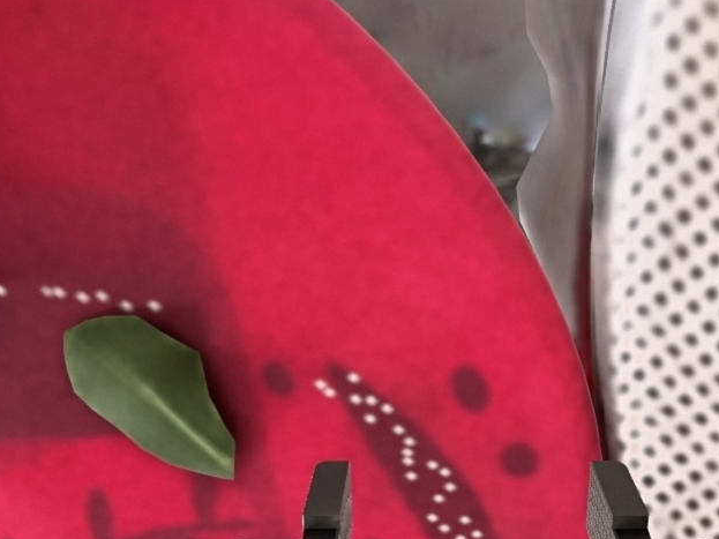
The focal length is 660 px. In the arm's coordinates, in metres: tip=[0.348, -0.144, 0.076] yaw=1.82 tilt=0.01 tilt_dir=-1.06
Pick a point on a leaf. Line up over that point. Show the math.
Leaf: at (164, 380)
Spot straight below the gripper: (459, 373)
Gap right in the picture ≈ -0.092 m
Gap up in the picture ≈ 0.001 m
Picture right, in the arm's axes = (cos(yaw), sin(yaw)) = (cos(1.82), sin(1.82)) = (-0.247, 0.969)
Picture up, in the arm's axes = (-sin(yaw), cos(yaw)) = (-0.969, -0.247)
Move = gap right * picture right + gap up * picture up = -0.092 * (-0.247, 0.969) + 0.001 * (-0.969, -0.247) = (0.022, -0.089) m
Target = tip + move = (0.348, -0.144) + (0.022, -0.089) = (0.370, -0.233) m
Length of the move = sqrt(0.022^2 + (-0.089)^2) = 0.092 m
Lined up to begin with (within 0.02 m)? 0.092 >= 0.02, so no
